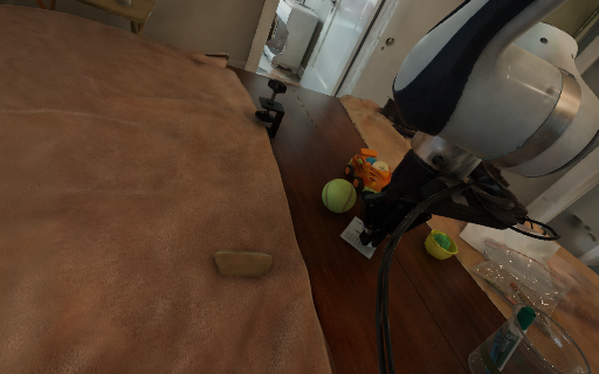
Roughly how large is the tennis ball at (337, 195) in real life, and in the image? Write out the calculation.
Real size ~ 6.3 cm
Edges: (322, 195), (356, 195)
Apparent size = 356 - 322 = 34 px
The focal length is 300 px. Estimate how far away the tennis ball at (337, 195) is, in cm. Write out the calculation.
Depth = focal length * real size / apparent size = 300 * 6.3 / 34 = 55.6 cm
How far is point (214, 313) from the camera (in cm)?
31.9
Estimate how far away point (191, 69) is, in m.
0.777
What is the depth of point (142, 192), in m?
0.409
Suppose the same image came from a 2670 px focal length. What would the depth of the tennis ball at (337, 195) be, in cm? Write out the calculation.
Depth = focal length * real size / apparent size = 2670 * 6.3 / 34 = 494.7 cm
